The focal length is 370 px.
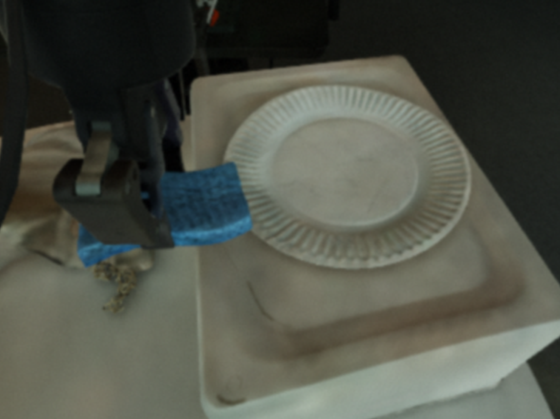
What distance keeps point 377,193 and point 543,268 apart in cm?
14.2

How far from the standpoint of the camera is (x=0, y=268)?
0.48m

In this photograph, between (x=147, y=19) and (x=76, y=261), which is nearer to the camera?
(x=147, y=19)

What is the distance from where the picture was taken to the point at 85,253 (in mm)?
237

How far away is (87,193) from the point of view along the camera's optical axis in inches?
6.16

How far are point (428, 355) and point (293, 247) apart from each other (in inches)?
4.68

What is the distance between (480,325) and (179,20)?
0.841 ft

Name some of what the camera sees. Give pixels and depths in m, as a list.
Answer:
- white paper plate (338,153): 0.354 m
- blue sponge (202,199): 0.264 m

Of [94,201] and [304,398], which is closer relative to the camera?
[94,201]

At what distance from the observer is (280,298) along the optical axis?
27.1 cm

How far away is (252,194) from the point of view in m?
0.32

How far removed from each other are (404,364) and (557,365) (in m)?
1.16

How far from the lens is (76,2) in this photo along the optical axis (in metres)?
0.13

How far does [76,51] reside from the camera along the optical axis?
14.0cm

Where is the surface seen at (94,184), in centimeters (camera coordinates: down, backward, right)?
(-1.0, -15.6, -7.2)

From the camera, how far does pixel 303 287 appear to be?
0.28 metres

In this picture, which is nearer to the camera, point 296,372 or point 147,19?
point 147,19

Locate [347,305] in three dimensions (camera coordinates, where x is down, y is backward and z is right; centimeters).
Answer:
(7.0, -26.4, 5.2)
